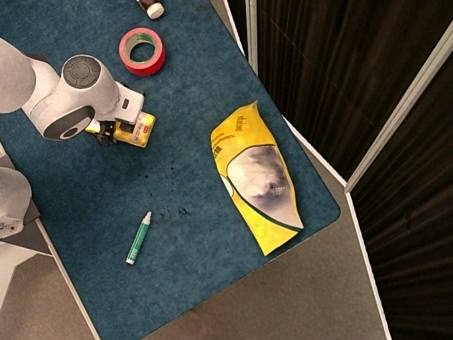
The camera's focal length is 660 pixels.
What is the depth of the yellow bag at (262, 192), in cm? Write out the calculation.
Physical span ≈ 30.6 cm
Edges: (228, 116), (285, 241)
Span in pixels = √((285 − 228)² + (241 − 116)²) = 137 px
Depth = focal length × physical span ÷ span in pixels = 660 × 30.6 ÷ 137 = 147.4 cm
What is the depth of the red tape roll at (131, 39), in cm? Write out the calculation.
Physical span ≈ 11.0 cm
Edges: (131, 30), (152, 73)
Span in pixels = √((152 − 131)² + (73 − 30)²) = 48 px
Depth = focal length × physical span ÷ span in pixels = 660 × 11.0 ÷ 48 = 151.2 cm
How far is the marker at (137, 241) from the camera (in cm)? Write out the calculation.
Physical span ≈ 13.1 cm
Edges: (129, 263), (151, 209)
Span in pixels = √((151 − 129)² + (263 − 209)²) = 58 px
Depth = focal length × physical span ÷ span in pixels = 660 × 13.1 ÷ 58 = 149.1 cm
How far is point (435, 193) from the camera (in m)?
1.240
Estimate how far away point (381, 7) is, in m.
1.115
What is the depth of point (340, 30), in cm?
132.4
